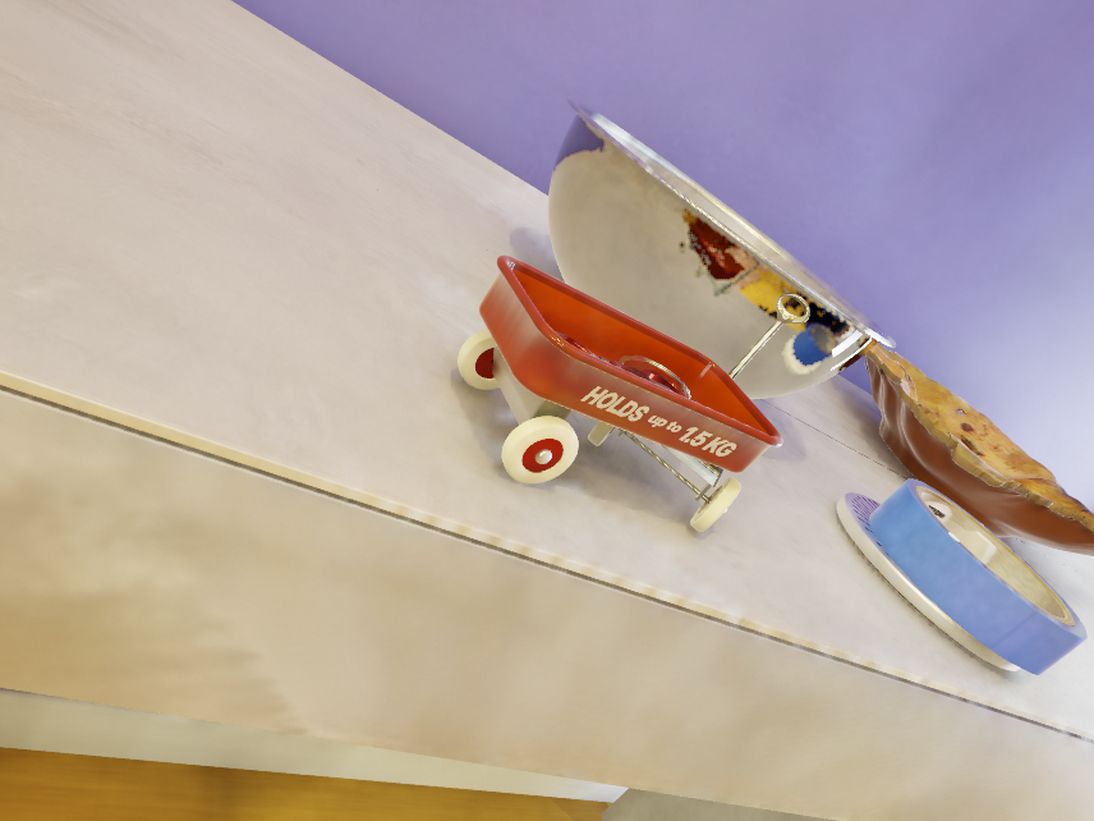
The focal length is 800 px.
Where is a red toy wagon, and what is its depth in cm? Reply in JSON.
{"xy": [542, 391], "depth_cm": 20.2}
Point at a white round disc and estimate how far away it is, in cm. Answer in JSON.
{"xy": [860, 509], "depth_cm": 38.6}
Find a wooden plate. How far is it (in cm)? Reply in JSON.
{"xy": [937, 425], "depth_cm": 52.8}
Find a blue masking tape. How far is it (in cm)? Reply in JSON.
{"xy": [931, 536], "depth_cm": 33.8}
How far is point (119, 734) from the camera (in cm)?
87.0
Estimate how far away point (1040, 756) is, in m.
0.351
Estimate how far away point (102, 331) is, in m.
0.164
